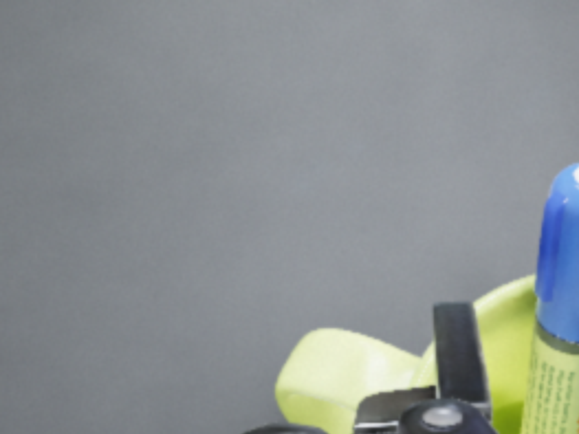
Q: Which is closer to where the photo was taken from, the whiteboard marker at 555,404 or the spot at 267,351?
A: the whiteboard marker at 555,404
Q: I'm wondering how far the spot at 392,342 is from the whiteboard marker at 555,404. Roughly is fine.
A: about 10 cm
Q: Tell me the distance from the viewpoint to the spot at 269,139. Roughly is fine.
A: about 35 cm
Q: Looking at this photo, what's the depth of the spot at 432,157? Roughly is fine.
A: about 34 cm
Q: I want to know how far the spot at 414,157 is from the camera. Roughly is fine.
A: about 35 cm
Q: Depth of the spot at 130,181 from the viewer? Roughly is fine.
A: about 35 cm
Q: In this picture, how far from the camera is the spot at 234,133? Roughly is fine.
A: about 36 cm
